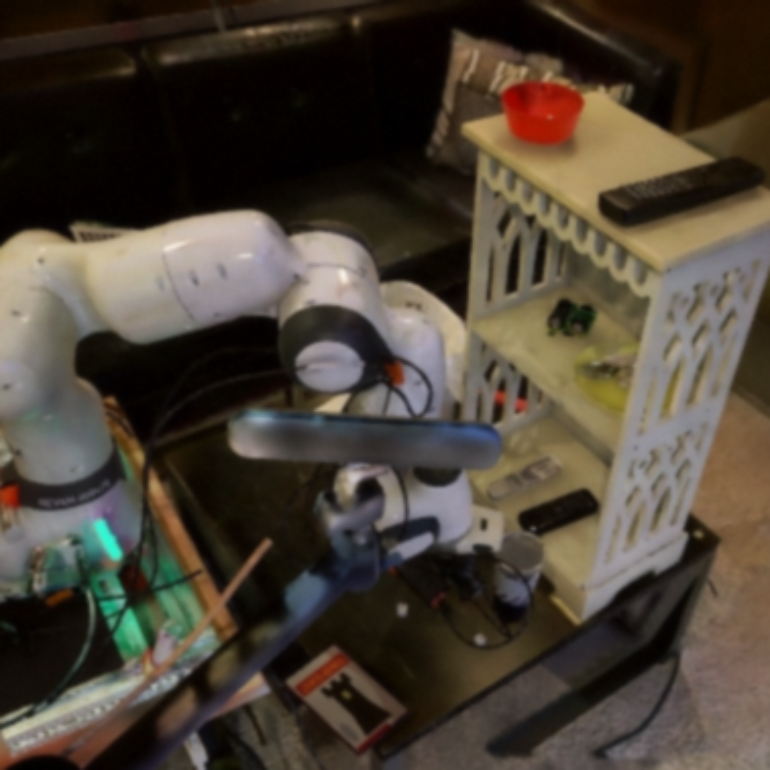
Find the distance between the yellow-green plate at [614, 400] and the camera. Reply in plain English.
From the lens, the yellow-green plate at [614, 400] is about 1.44 metres away.
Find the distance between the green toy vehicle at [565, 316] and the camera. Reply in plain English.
From the lens, the green toy vehicle at [565, 316] is about 1.52 metres away.
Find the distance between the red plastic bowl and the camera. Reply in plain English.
From the lens, the red plastic bowl is about 1.34 metres away.
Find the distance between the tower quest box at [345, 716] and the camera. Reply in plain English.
From the lens, the tower quest box at [345, 716] is about 1.44 metres away.
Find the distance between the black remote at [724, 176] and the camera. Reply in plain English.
From the lens, the black remote at [724, 176] is about 1.22 metres away.
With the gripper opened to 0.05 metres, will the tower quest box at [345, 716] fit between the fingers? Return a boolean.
false
